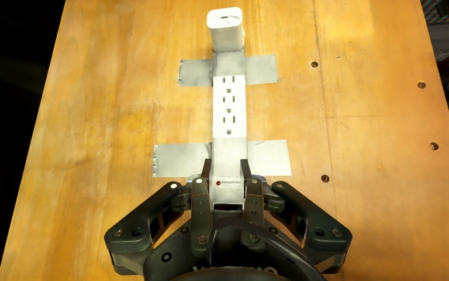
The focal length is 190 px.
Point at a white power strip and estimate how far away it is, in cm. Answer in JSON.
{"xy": [230, 87], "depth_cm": 25.0}
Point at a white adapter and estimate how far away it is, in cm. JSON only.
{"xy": [230, 37], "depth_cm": 23.7}
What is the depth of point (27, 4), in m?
0.34
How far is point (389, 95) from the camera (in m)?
0.25
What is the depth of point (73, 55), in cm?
33.5
